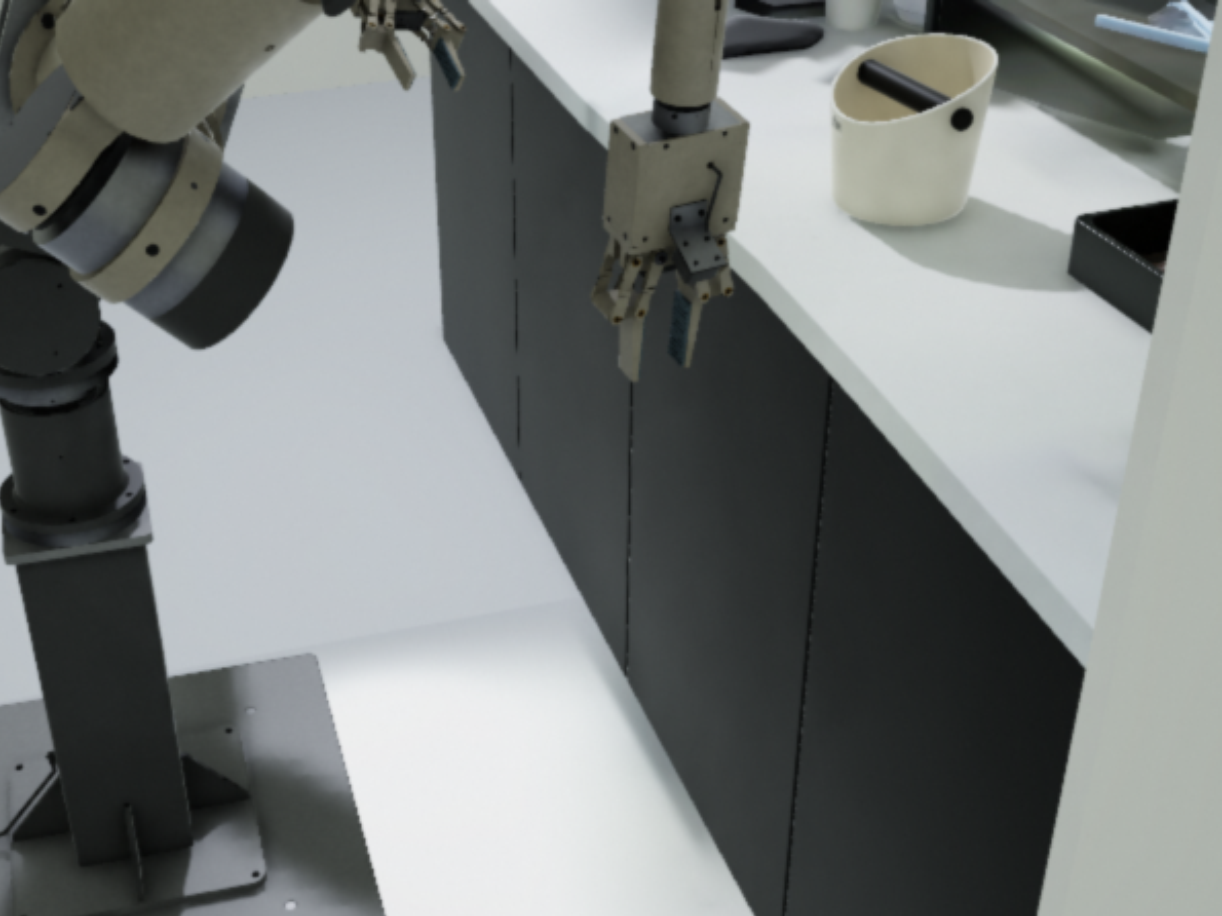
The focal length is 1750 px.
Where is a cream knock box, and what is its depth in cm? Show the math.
Position in the image: (937, 118)
Endpoints: (829, 109), (979, 142)
Size in pixels = sqrt((979 - 829)^2 + (142 - 109)^2) = 154 px
Physical size: about 14.2 cm
Distance = focal length * physical size / size in pixels = 1750 * 14.2 / 154 = 161.4 cm
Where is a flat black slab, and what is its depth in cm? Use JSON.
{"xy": [789, 37], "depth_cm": 213.2}
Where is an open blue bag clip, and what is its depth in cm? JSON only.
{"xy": [1128, 25], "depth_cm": 173.2}
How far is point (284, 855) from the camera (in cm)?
182.4
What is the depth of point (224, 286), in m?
1.053
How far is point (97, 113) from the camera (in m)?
0.978
